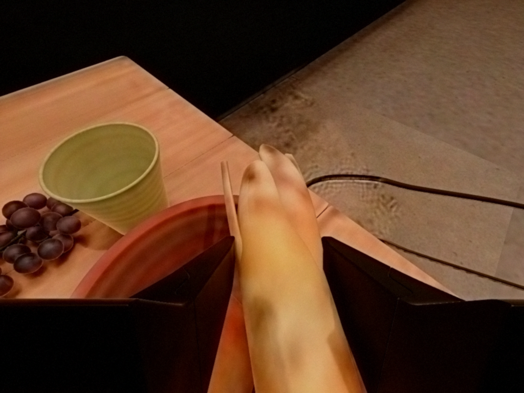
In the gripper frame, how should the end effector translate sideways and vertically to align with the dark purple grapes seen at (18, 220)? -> Left 7.5 inches; down 0.7 inches
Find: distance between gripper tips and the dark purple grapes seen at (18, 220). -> Roughly 8.0 inches
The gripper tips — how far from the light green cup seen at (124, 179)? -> Roughly 7.4 inches
